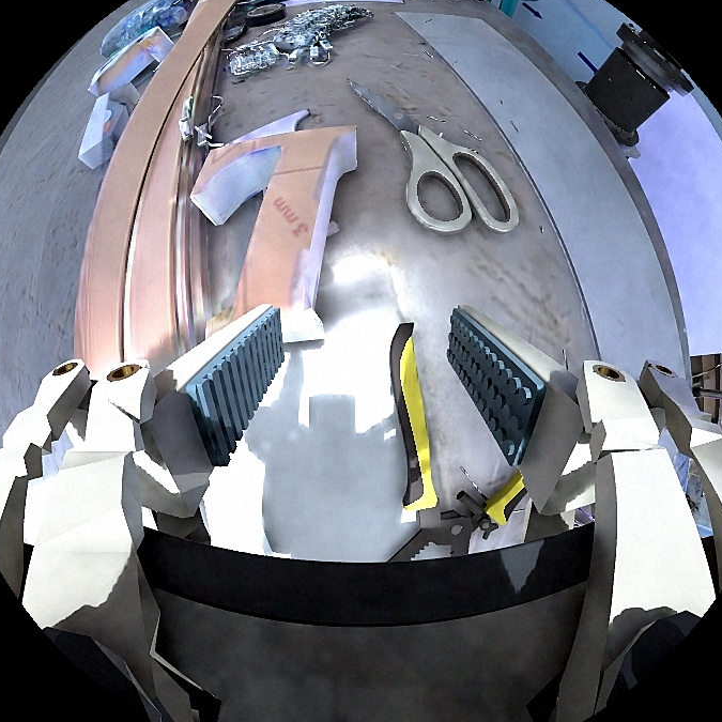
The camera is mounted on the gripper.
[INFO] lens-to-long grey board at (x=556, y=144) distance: 17.3 centimetres
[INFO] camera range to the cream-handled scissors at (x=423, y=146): 16.4 centimetres
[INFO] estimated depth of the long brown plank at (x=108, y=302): 13.8 centimetres
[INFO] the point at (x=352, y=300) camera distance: 16.8 centimetres
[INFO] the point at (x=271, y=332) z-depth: 8.5 centimetres
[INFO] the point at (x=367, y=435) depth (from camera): 16.5 centimetres
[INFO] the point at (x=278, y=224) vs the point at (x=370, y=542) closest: the point at (x=278, y=224)
